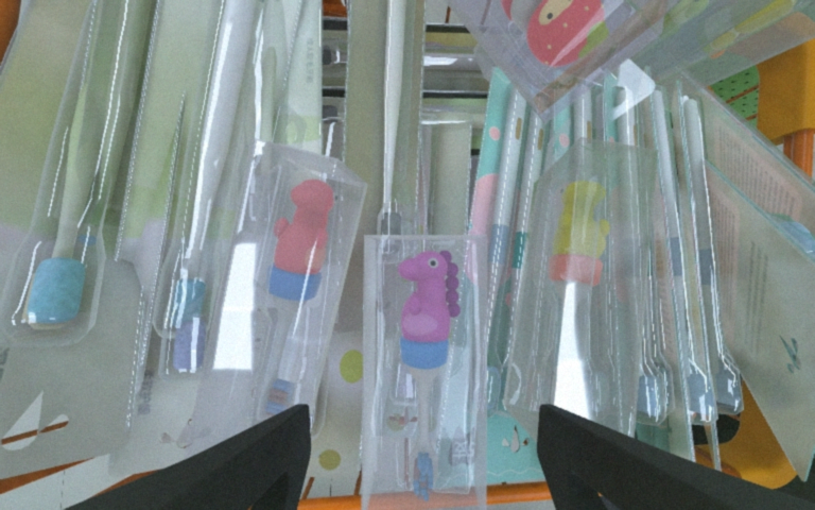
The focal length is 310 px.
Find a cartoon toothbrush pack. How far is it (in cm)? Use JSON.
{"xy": [441, 293], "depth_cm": 12.5}
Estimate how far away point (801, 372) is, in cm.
12.8
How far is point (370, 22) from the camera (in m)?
0.173
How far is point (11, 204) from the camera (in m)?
0.114
